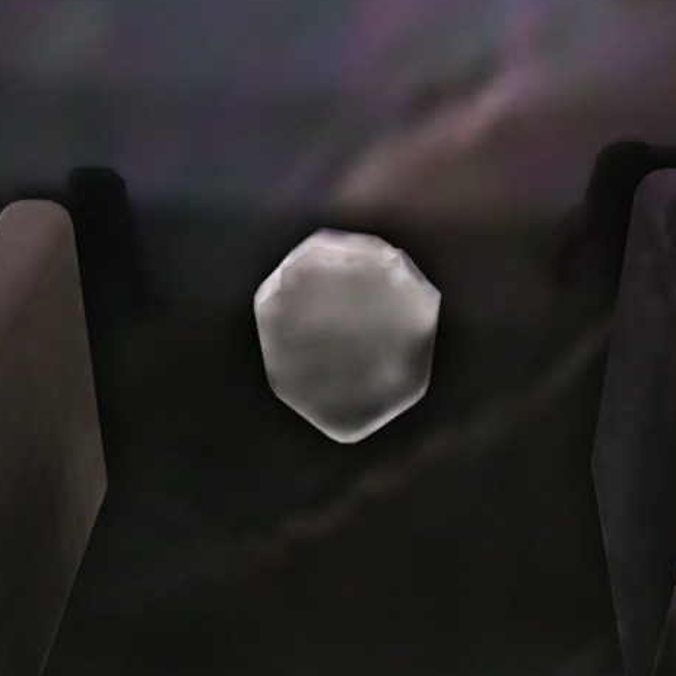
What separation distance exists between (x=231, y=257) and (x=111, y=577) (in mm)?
36

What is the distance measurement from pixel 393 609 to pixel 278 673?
1.4 centimetres

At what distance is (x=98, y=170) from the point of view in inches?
3.26

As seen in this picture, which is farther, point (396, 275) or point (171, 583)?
point (171, 583)

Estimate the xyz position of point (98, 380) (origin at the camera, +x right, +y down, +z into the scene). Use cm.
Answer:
(-2.0, 0.4, 9.3)

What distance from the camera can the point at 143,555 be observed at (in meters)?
0.10

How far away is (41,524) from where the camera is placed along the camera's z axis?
0.212ft

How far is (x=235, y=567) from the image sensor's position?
10.4 centimetres

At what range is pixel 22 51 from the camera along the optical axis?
0.08 metres

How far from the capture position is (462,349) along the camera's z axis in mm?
91

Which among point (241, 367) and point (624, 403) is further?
point (241, 367)

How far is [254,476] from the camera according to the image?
0.10m

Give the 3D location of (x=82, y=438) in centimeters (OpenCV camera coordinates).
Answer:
(-1.7, 0.7, 7.3)

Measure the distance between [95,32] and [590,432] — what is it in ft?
0.17

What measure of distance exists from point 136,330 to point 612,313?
0.04 m

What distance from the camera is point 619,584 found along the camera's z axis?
6.6 cm

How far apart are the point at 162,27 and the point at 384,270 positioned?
2.3cm

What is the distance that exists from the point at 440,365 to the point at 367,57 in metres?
0.03

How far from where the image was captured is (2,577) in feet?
0.19

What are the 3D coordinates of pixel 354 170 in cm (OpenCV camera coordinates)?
(0.1, -1.3, 8.2)
